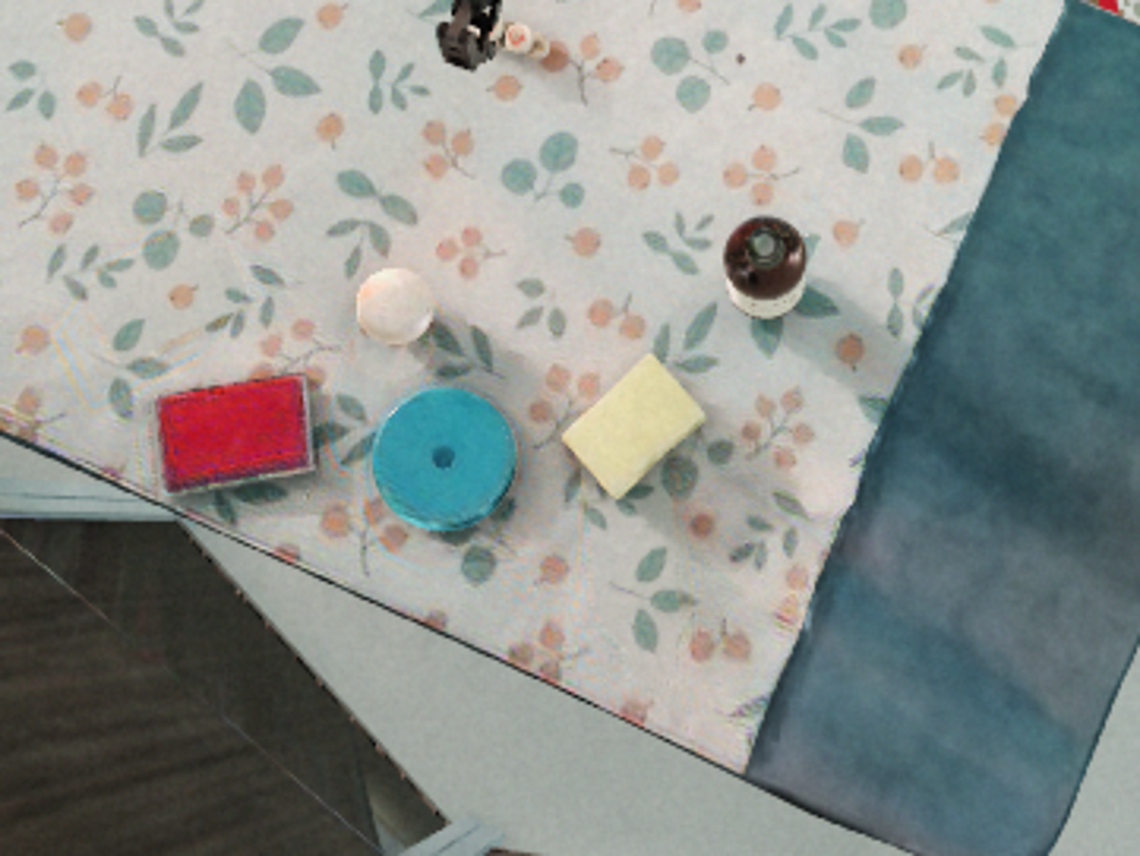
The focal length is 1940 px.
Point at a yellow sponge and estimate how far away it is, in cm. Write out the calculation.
Position in the image: (658, 424)
Endpoints: (587, 468), (679, 385)
Apparent size = √((679 - 587)² + (468 - 385)²) = 124 px
Physical size ≈ 10.0 cm
Distance = focal length · physical size / apparent size = 1940 · 10.0 / 124 = 156.5 cm
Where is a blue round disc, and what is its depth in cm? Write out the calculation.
Position in the image: (462, 465)
Endpoints: (372, 458), (517, 458)
Apparent size = 517 - 372 = 145 px
Physical size ≈ 11.8 cm
Distance = focal length · physical size / apparent size = 1940 · 11.8 / 145 = 157.9 cm
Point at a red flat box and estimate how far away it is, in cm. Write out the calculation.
Position in the image: (203, 437)
Endpoints: (158, 446), (309, 421)
Apparent size = √((309 - 158)² + (446 - 421)²) = 153 px
Physical size ≈ 12.5 cm
Distance = focal length · physical size / apparent size = 1940 · 12.5 / 153 = 158.5 cm
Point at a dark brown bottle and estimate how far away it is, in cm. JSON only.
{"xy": [750, 285], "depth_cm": 146.7}
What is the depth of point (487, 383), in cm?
161.1
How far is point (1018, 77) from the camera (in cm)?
164.8
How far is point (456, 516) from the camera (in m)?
1.58
